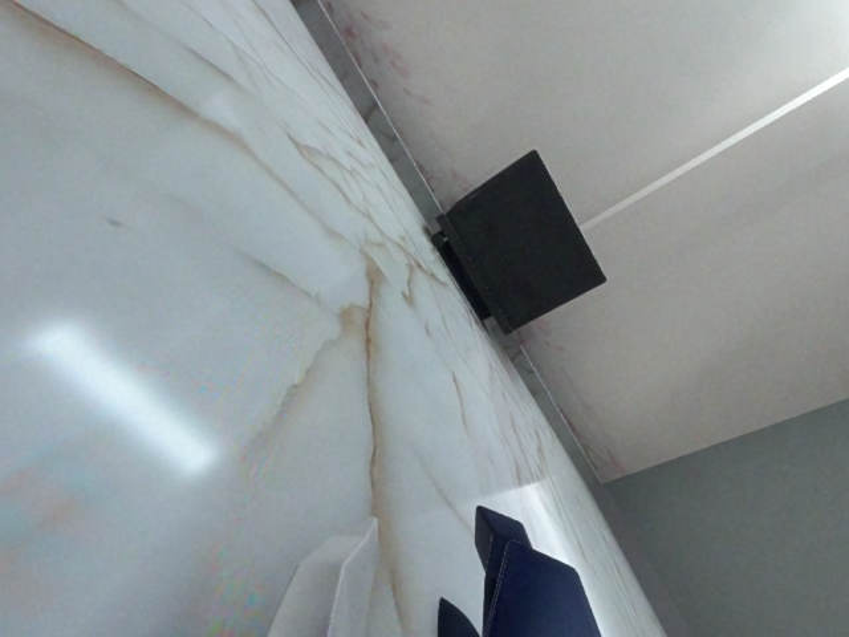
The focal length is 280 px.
Q1. How far is the spot at pixel [293, 535] from the tool's pointing line, up or down, in the wrist camera image? Report lengths in cm. Reply in plain English.
A1. In the eye-in-hand camera, the up/down gap between the gripper's aim and the spot at pixel [293, 535] is 1.4 cm down.

Q2. Find the gripper-frame vertical offset from the pointing axis to the spot at pixel [186, 89]. Report lengths in cm. Reply in plain English.
A2. According to the wrist camera, the spot at pixel [186, 89] sits relative to the claw's center line at 18.9 cm up.

Q3. How far past the fingertips, in the pointing direction, is the spot at pixel [293, 535]? Report lengths in cm. Reply in plain English.
A3. Along the tool axis, the spot at pixel [293, 535] sits beyond the tool tip by 1.1 cm.

Q4. Give me the fingertip distance to the spot at pixel [89, 283]. Report lengths in cm. Reply in plain English.
A4. Distance from the claw tips to the spot at pixel [89, 283] is estimated at 12.4 cm.

Q5. how far is the spot at pixel [186, 89] in front of gripper along the direction its pointing
Report lengths in cm. Reply in plain English.
A5. Looking down the gripper's axis, the fingertips are behind the spot at pixel [186, 89] by 12.7 cm.

